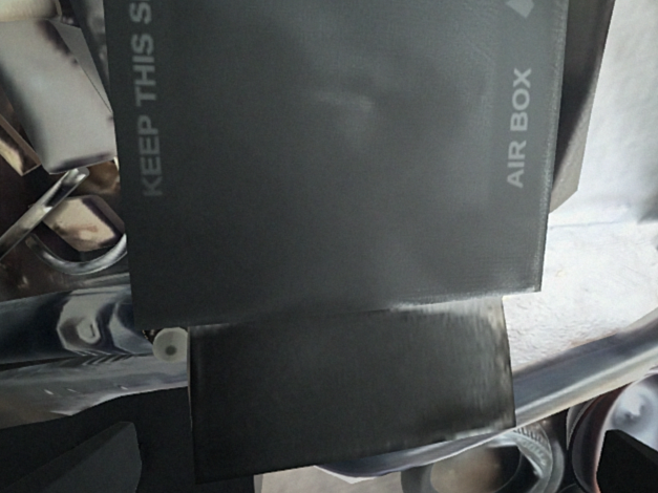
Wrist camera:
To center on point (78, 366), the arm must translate left.
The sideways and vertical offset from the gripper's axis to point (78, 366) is 0.120 m to the left and 0.044 m down.
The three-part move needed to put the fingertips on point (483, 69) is 0.031 m to the right, 0.077 m up and 0.051 m forward.
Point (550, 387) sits 0.090 m from the gripper's fingertips.
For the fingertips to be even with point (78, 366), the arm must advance 0.085 m.
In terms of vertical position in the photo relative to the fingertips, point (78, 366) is further up.
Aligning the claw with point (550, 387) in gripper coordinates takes 0.064 m to the right and 0.029 m down.
